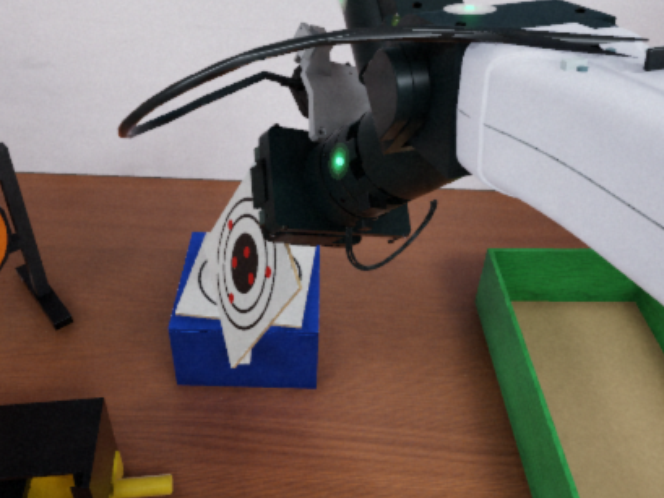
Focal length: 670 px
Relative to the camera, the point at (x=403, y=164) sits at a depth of 33.9 cm.
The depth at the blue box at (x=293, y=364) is 65.7 cm.
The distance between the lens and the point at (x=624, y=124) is 17.8 cm.
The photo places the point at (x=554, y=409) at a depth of 67.3 cm.
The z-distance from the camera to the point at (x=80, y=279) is 78.5 cm.
